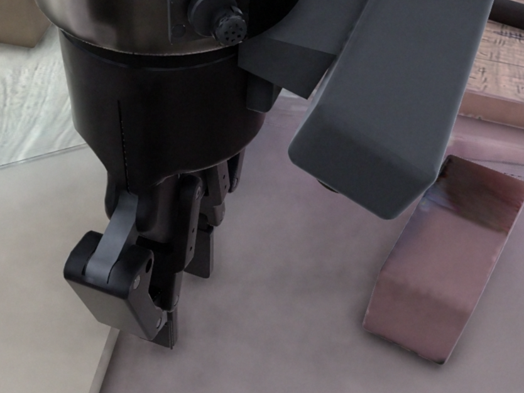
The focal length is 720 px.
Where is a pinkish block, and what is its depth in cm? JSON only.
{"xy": [421, 314], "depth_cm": 34.0}
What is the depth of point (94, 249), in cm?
26.6
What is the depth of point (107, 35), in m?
0.204
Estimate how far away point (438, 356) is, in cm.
35.3
